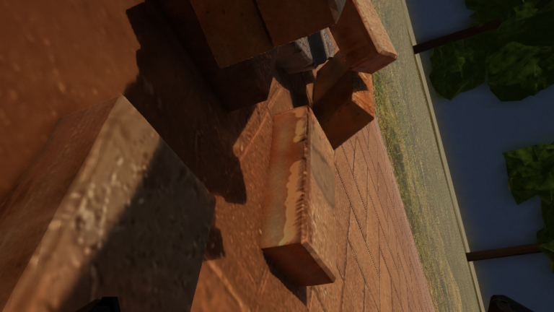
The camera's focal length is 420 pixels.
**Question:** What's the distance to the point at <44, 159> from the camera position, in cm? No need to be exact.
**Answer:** Somewhere near 21 centimeters.

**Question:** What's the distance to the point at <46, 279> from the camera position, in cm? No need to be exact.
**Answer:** Somewhere near 16 centimeters.

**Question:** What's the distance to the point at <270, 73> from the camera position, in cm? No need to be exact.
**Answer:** Somewhere near 43 centimeters.

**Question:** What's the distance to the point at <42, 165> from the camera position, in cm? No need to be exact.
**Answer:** Somewhere near 21 centimeters.

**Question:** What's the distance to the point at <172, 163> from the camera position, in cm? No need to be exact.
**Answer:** Somewhere near 24 centimeters.

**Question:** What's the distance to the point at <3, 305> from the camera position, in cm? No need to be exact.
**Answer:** Somewhere near 14 centimeters.

